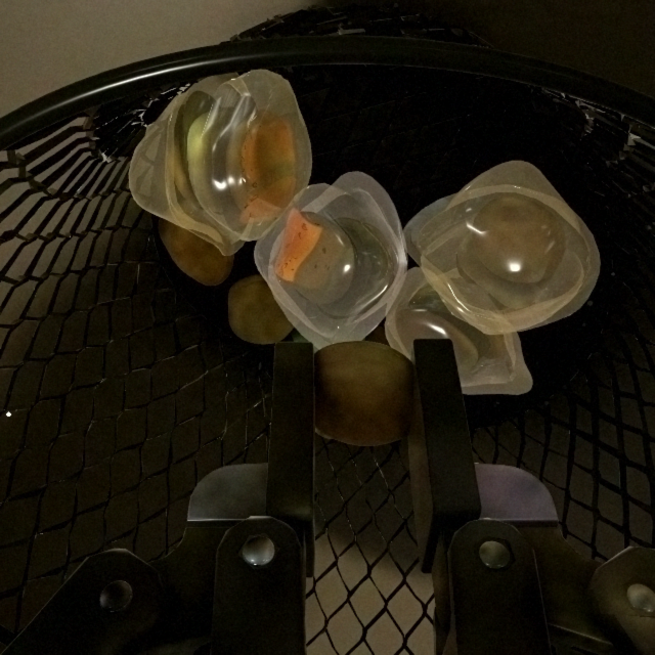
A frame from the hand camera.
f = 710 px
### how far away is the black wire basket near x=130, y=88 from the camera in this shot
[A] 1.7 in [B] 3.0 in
B

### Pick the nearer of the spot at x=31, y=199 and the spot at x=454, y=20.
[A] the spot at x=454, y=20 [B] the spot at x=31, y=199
A

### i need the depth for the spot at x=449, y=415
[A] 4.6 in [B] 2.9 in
A

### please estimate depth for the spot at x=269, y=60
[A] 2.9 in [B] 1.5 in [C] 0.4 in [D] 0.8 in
A

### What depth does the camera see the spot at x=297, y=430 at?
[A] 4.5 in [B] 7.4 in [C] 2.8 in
A

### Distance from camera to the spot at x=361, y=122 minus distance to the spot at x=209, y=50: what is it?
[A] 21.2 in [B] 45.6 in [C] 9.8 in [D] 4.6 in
D

